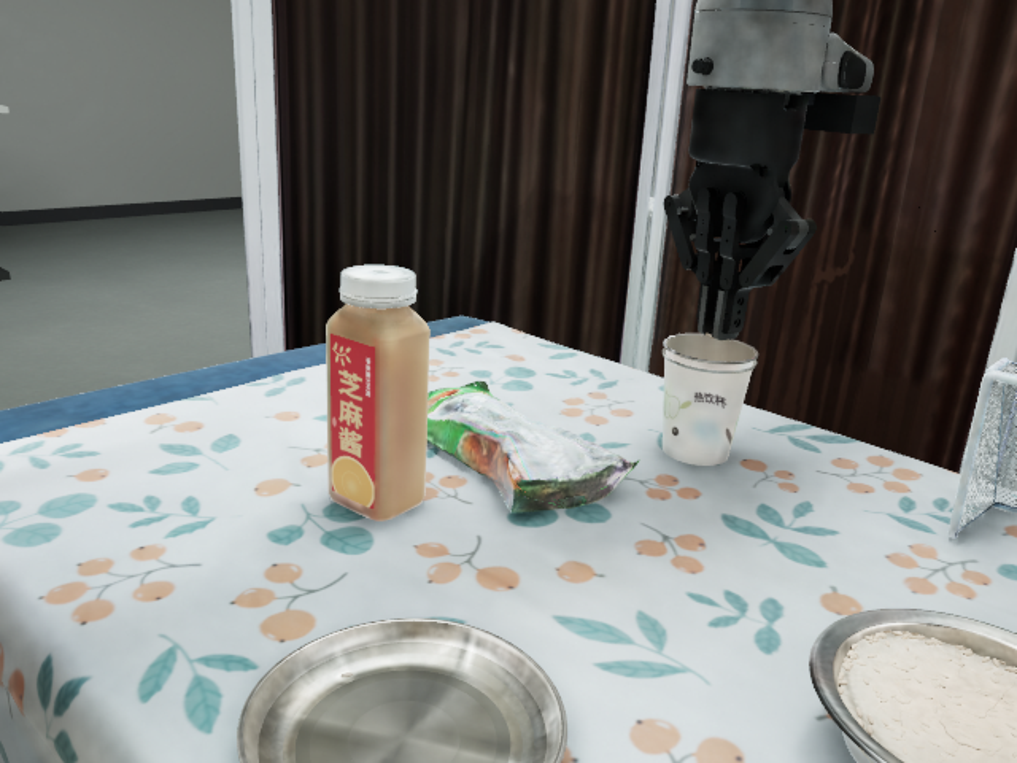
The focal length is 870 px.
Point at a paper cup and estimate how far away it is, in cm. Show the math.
Position in the image: (730, 356)
Opposite edges: (662, 345), (754, 359)
Span in the image = sqrt((754 - 662)**2 + (359 - 345)**2) = 93 px
Actual span ~ 6.8 cm
Depth = focal length * actual span / span in the image = 870 * 6.8 / 93 = 63.6 cm
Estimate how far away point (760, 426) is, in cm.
74.9
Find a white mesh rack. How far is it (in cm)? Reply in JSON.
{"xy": [986, 398], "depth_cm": 53.9}
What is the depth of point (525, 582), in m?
0.498
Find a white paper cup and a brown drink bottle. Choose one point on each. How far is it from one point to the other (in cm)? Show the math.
White paper cup: at (711, 399), depth ~ 64.2 cm
Brown drink bottle: at (380, 417), depth ~ 52.8 cm
Difference in the image plane ~ 22.8 cm
Depth difference = 64.2 - 52.8 = 11.4 cm
Total distance = sqrt(difference in the image plane**2 + depth difference**2) = sqrt(22.8**2 + 11.4**2) = 25.5 cm
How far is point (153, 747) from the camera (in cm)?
36.3
